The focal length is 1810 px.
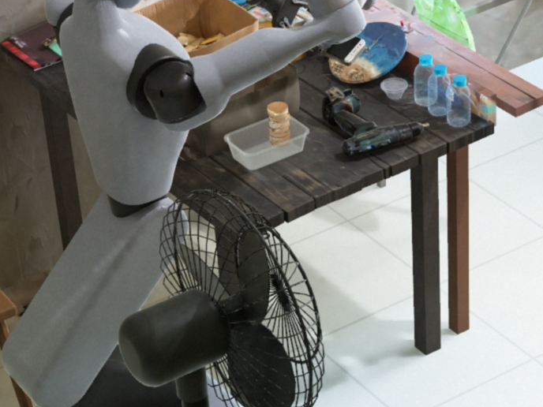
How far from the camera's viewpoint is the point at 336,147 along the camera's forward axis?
4170 mm

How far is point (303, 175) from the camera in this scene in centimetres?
407.8

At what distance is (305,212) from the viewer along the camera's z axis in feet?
13.087

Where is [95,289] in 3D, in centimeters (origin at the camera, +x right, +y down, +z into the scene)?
(-36.5, 18.0, 376.4)

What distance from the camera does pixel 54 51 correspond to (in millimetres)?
4635

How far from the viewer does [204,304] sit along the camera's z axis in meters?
2.792

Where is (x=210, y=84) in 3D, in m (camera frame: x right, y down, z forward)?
(-0.116, -0.228, 3.445)

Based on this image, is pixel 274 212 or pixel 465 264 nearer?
pixel 274 212

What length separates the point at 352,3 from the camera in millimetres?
3463

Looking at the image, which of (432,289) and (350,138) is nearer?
(350,138)

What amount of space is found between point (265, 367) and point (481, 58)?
1777 mm

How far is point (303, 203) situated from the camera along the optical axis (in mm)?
3981

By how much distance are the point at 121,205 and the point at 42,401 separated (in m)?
0.448

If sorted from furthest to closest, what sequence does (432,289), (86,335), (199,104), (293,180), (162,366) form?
(432,289) → (293,180) → (86,335) → (199,104) → (162,366)

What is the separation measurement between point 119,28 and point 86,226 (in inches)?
20.35

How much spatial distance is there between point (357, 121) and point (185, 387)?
145.1cm

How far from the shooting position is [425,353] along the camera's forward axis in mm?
4685
